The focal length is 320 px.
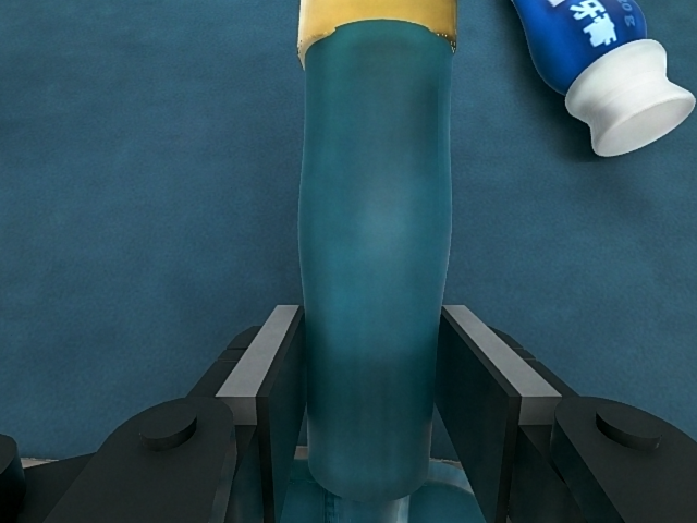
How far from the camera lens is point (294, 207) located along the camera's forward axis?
14.7cm

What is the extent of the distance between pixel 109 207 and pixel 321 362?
14.3 centimetres

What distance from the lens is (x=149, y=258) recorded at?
0.456ft

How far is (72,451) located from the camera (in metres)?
0.115

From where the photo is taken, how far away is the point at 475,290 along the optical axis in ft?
0.443

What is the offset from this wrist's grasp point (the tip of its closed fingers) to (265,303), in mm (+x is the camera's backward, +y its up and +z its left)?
(-61, 4, 40)

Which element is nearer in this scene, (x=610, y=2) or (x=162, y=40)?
(x=610, y=2)

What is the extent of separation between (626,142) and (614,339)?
0.085 metres

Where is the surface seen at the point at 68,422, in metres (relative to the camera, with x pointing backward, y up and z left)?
(-0.118, -0.060, 0.104)

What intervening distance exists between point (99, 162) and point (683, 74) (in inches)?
12.16

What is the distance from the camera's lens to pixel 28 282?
135 millimetres

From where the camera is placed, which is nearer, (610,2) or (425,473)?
(425,473)

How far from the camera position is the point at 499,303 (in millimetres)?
133

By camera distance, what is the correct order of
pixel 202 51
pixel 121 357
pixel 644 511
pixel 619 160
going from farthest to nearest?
pixel 202 51 → pixel 619 160 → pixel 121 357 → pixel 644 511

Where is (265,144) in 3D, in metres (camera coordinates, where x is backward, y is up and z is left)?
(-0.158, 0.058, 0.041)

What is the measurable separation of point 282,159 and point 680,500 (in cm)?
15.8

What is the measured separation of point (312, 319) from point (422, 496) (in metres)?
0.044

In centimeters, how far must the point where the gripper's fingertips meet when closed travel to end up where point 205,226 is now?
10.7

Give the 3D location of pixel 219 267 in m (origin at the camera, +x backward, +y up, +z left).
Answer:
(-0.138, -0.003, 0.056)

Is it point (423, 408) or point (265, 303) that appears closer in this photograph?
point (423, 408)

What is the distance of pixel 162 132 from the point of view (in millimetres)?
160

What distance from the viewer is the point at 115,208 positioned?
0.147m

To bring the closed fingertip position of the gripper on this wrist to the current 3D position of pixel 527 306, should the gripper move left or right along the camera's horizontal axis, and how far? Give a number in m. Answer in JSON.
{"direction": "right", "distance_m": 0.070}

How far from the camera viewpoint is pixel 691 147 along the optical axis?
158 mm

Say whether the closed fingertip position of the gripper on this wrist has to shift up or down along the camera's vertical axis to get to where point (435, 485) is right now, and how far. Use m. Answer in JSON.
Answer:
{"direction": "down", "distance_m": 0.025}

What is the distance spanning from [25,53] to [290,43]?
0.147 meters

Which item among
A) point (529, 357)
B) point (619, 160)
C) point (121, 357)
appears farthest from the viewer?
point (619, 160)
